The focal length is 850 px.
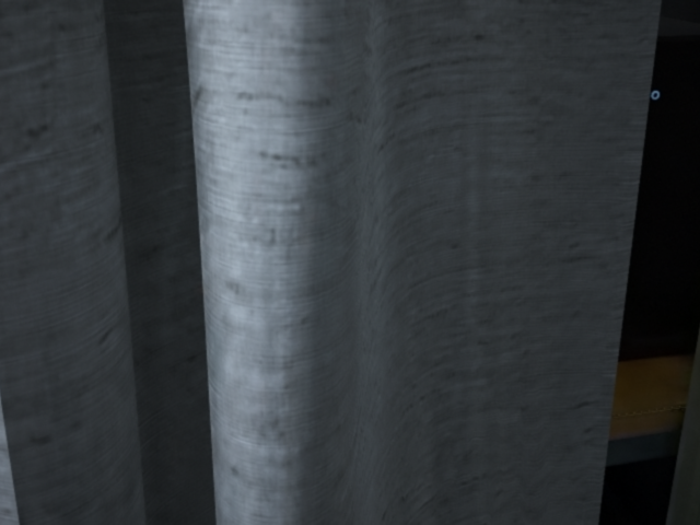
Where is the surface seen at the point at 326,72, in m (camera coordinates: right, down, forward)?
(-0.005, -0.038, 0.169)

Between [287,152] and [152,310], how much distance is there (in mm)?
114

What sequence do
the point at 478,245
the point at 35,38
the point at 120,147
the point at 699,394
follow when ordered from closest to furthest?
the point at 35,38 → the point at 120,147 → the point at 478,245 → the point at 699,394

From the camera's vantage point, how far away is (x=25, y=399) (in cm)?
17.9

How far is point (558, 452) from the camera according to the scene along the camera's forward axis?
0.369m

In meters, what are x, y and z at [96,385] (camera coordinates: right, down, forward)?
(-0.058, 0.028, 0.192)

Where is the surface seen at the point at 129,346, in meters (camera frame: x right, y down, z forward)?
(-0.055, 0.021, 0.209)

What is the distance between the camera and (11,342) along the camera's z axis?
173 millimetres

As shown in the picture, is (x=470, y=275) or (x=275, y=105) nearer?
(x=275, y=105)

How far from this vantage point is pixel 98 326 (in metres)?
0.190

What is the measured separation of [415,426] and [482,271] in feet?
0.220

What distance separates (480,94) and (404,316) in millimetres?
85

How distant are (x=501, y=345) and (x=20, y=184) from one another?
0.739ft

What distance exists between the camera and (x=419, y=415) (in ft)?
1.107

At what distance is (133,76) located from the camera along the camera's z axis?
0.243 m

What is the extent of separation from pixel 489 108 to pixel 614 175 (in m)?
0.055

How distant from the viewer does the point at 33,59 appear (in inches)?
6.34

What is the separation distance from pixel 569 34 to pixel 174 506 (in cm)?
21.5

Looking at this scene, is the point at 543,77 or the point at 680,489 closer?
the point at 543,77

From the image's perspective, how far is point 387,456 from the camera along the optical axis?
315 mm

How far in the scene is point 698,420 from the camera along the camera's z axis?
1183 mm

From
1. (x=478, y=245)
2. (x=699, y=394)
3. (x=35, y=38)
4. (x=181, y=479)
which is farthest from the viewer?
(x=699, y=394)

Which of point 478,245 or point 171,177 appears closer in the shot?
point 171,177
